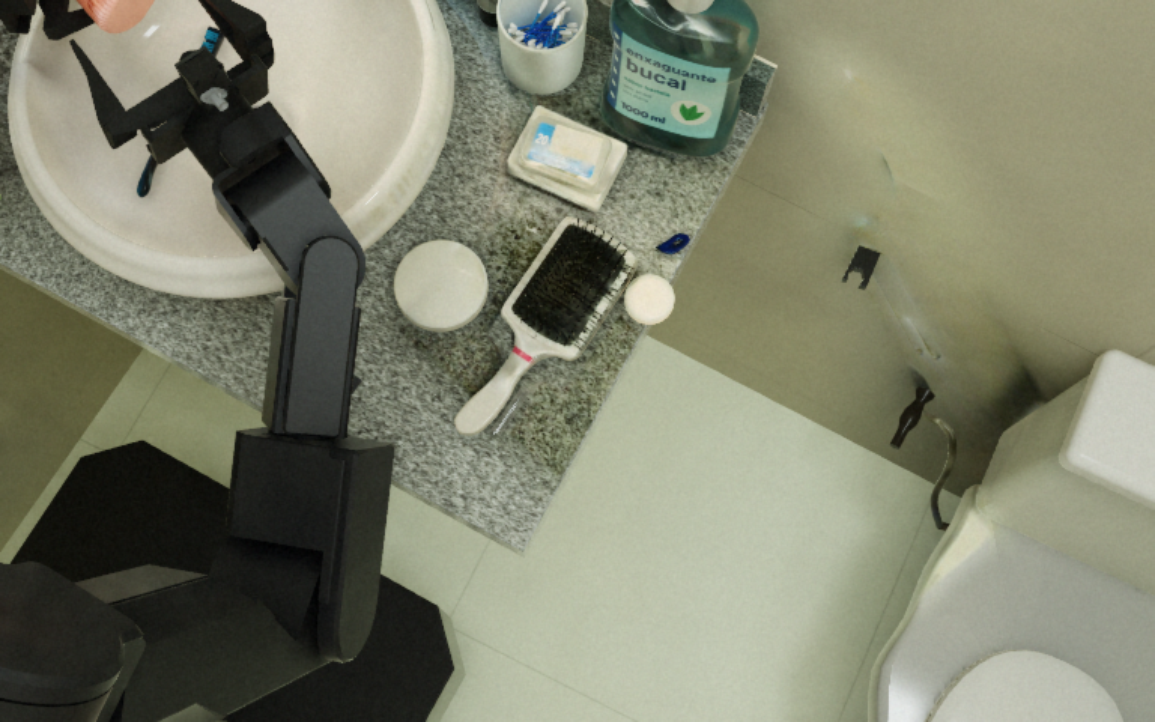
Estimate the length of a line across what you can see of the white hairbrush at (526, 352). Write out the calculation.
Physical size ≈ 22.7 cm
Opposite edges: (471, 436), (606, 233)
Apparent size = √((606 - 471)² + (436 - 233)²) = 244 px
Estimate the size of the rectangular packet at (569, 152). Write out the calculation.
Physical size ≈ 7.9 cm
Opposite edges: (526, 137), (605, 166)
Apparent size = √((605 - 526)² + (166 - 137)²) = 84 px
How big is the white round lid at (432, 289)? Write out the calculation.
Physical size ≈ 8.6 cm
Opposite edges: (399, 306), (483, 264)
Apparent size = √((483 - 399)² + (306 - 264)²) = 94 px
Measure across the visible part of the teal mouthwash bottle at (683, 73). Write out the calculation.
Physical size ≈ 11.9 cm
Opposite edges: (610, 66), (741, 80)
Apparent size = √((741 - 610)² + (80 - 66)²) = 132 px
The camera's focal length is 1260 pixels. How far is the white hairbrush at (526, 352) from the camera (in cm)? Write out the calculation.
Distance from the camera = focal length · physical size / apparent size = 1260 · 22.7 / 244 = 117.2 cm
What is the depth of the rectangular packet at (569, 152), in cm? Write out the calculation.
Distance from the camera = focal length · physical size / apparent size = 1260 · 7.9 / 84 = 118.5 cm
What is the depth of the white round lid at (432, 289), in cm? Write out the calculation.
Distance from the camera = focal length · physical size / apparent size = 1260 · 8.6 / 94 = 115.3 cm
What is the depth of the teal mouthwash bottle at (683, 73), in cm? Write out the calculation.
Distance from the camera = focal length · physical size / apparent size = 1260 · 11.9 / 132 = 113.6 cm
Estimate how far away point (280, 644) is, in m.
0.882
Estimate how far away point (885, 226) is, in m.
1.331
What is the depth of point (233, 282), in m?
1.039
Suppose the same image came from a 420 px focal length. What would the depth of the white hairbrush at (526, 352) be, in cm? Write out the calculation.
Distance from the camera = focal length · physical size / apparent size = 420 · 22.7 / 244 = 39.1 cm
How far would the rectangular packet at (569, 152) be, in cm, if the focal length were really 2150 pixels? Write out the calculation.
Distance from the camera = focal length · physical size / apparent size = 2150 · 7.9 / 84 = 202.2 cm
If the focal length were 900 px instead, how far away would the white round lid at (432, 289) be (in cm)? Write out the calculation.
Distance from the camera = focal length · physical size / apparent size = 900 · 8.6 / 94 = 82.3 cm
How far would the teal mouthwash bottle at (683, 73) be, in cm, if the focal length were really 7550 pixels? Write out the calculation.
Distance from the camera = focal length · physical size / apparent size = 7550 · 11.9 / 132 = 680.6 cm
